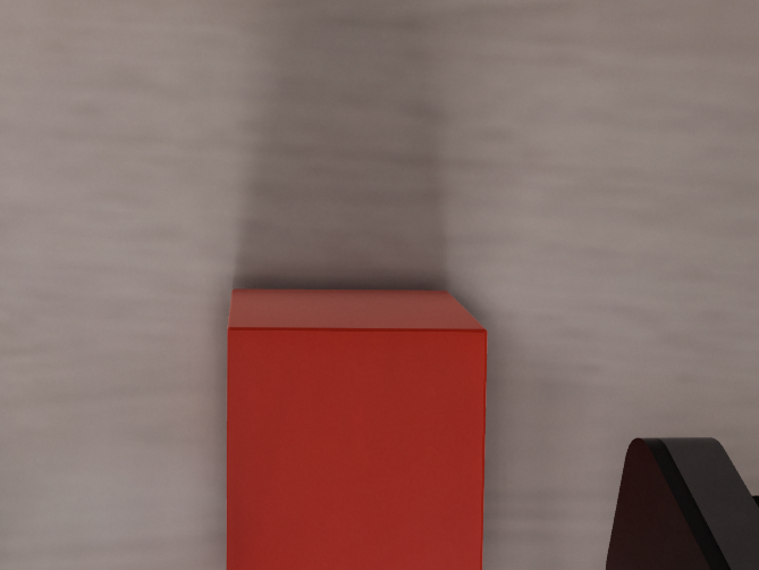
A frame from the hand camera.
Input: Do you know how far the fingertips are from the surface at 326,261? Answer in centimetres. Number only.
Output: 6
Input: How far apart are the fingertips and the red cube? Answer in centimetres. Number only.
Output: 3
